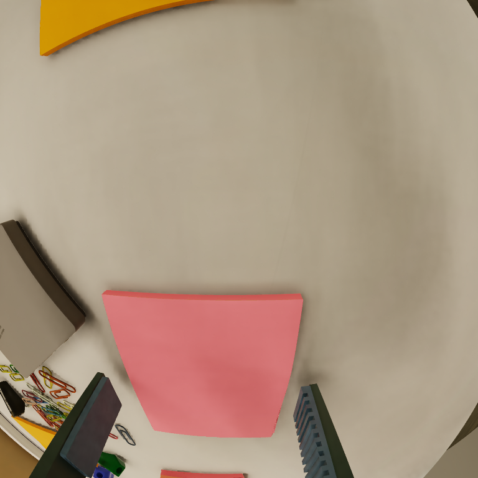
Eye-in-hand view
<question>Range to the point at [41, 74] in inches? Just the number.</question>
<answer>2.3</answer>
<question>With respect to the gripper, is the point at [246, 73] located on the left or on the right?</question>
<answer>right</answer>
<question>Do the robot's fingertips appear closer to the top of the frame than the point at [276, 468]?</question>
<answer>yes</answer>
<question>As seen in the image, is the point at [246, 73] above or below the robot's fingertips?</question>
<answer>above</answer>
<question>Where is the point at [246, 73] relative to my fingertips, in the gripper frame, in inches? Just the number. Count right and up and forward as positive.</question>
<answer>[0.7, 5.0, 0.4]</answer>
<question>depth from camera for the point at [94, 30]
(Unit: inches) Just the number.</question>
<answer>2.1</answer>
